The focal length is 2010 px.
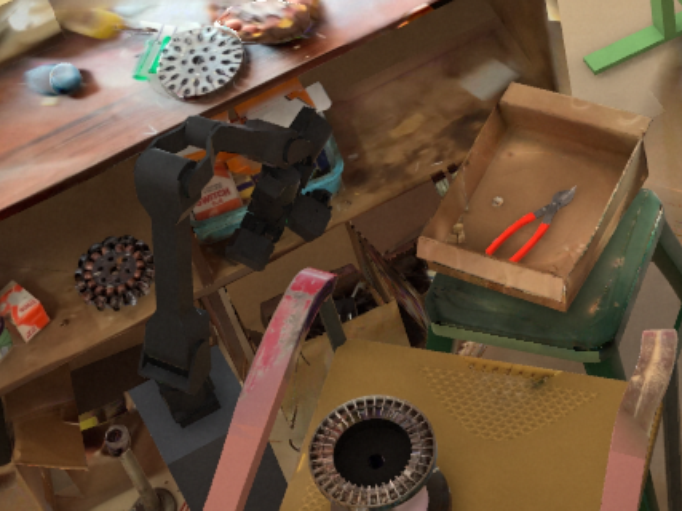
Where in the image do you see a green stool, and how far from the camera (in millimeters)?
(484, 307), 2763 millimeters

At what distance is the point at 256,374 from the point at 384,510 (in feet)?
0.802

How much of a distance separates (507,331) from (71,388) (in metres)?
0.780

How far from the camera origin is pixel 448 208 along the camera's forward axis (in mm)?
2812

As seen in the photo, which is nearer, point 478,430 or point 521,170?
point 478,430

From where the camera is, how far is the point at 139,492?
3.148 metres

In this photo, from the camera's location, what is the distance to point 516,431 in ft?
8.624

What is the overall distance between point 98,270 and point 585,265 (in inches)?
29.20

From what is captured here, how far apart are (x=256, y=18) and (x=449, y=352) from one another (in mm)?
540

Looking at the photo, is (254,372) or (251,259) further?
(251,259)

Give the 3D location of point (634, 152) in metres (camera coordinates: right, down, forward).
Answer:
(0.405, -0.142, 2.777)

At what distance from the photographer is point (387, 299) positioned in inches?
125.23

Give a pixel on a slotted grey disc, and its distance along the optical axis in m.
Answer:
[218,55], 2.733 m

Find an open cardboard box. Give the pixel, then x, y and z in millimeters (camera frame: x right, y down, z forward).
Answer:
[601, 146], at (368, -154, 2841)

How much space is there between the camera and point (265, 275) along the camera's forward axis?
3315mm

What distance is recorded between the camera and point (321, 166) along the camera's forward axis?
9.861ft

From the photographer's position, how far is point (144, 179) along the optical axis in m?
2.514

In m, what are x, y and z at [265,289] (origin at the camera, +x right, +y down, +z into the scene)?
(-0.125, 0.057, 3.343)

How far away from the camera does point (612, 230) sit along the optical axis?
278.8cm

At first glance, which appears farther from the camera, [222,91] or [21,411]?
[21,411]
